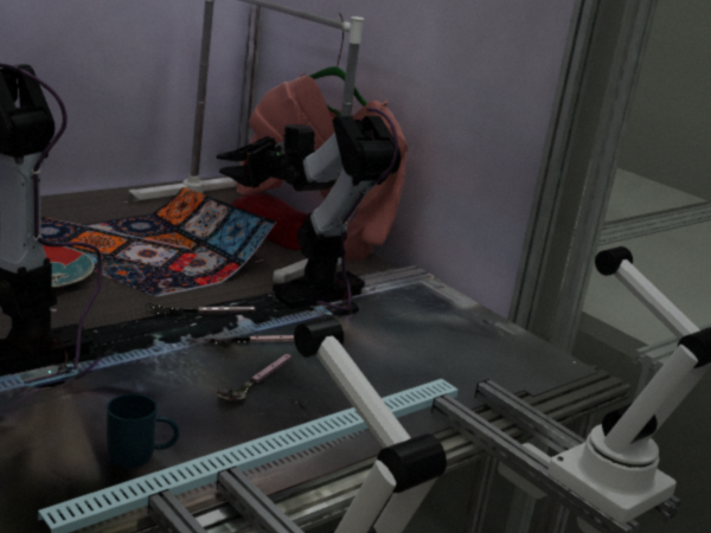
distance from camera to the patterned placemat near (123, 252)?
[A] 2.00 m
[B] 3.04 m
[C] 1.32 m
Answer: A
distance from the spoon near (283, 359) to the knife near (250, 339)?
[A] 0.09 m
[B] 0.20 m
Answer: A
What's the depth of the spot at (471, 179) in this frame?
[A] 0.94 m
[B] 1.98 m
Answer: B
